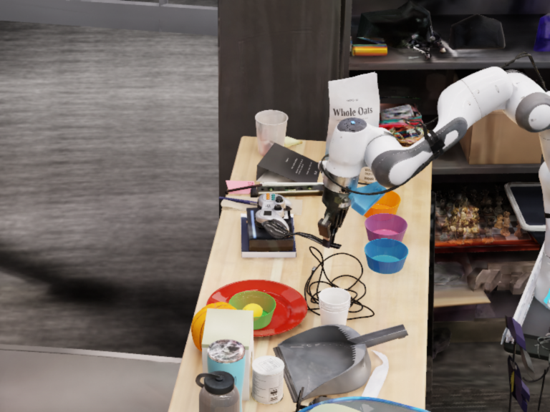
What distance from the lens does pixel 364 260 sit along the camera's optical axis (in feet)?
13.554

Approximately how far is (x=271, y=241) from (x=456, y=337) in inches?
62.93

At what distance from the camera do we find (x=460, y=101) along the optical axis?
371.3cm

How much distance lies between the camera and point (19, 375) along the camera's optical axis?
528.6cm

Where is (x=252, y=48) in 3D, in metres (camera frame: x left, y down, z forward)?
(0.072, -0.508, 4.886)

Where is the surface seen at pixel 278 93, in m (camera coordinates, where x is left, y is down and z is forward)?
(-0.013, -0.369, 4.968)

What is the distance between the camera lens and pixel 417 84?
5.464 m

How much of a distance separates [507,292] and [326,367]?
1.902 metres

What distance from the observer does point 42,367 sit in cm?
532.7

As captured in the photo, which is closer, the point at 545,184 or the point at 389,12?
the point at 545,184

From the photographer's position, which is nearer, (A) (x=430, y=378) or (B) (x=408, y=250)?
(B) (x=408, y=250)

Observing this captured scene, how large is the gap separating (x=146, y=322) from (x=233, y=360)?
2203mm

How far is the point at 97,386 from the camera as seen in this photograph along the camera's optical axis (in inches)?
205.88

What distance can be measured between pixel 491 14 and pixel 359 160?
181.5cm

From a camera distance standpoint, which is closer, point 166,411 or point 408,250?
point 408,250

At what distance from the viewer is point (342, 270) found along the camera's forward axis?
408.8cm

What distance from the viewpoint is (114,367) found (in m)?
5.331
